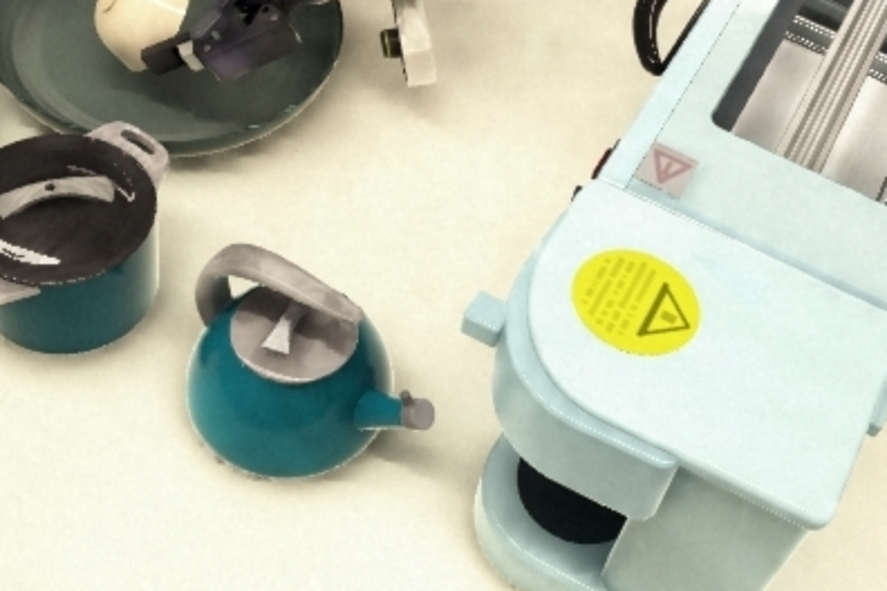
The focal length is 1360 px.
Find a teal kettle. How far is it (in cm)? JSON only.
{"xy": [278, 439], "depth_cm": 76.9}
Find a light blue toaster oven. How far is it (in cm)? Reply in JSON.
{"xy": [617, 334], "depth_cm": 64.8}
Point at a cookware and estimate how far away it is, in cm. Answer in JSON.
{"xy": [16, 193], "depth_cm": 77.8}
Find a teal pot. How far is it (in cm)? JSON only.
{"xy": [43, 332], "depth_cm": 80.0}
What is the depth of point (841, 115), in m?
0.798
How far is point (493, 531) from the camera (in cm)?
76.1
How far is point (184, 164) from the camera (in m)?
0.932
